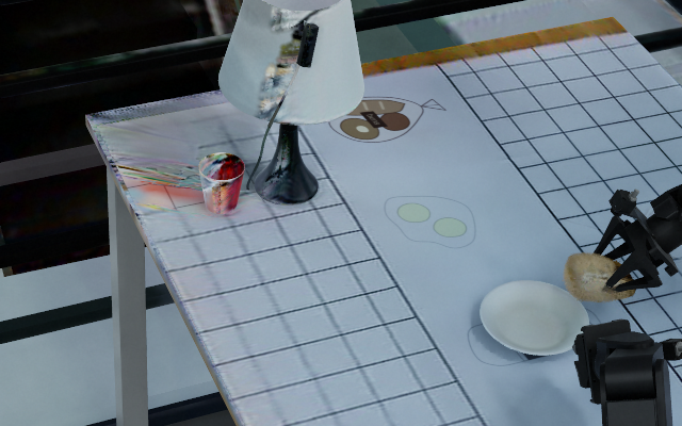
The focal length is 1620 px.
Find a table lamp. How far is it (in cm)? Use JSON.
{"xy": [320, 38], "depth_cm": 229.6}
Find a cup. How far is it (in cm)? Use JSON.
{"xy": [217, 187], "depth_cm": 244.1}
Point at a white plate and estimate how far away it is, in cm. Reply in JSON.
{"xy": [515, 314], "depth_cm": 233.9}
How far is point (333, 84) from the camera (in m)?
2.339
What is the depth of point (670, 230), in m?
2.223
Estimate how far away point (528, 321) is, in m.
2.330
